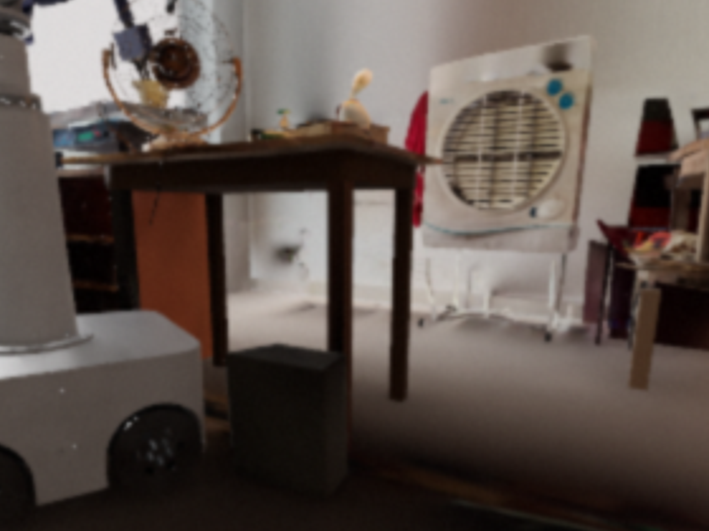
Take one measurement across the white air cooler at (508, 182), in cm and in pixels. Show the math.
True span: about 69.3 cm
Edge pixels: (425, 174), (581, 189)
Span in pixels = sqrt((581 - 425)^2 + (189 - 174)^2) = 157 px
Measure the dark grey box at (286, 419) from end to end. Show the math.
True span: about 32.1 cm
Edge pixels: (286, 344), (286, 488)
Span in pixels = 488 - 344 = 144 px
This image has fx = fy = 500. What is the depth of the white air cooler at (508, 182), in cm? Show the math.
Distance from the camera = focal length * true span / span in pixels = 500 * 69.3 / 157 = 220.7 cm
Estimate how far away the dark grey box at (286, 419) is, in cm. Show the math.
Distance from the camera = focal length * true span / span in pixels = 500 * 32.1 / 144 = 111.5 cm
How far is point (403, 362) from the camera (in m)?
1.605
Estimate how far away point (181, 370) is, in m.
1.067
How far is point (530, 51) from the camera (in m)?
2.157
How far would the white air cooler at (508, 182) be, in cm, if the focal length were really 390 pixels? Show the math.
Distance from the camera = focal length * true span / span in pixels = 390 * 69.3 / 157 = 172.1 cm
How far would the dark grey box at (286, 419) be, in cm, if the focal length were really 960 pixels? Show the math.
Distance from the camera = focal length * true span / span in pixels = 960 * 32.1 / 144 = 214.0 cm
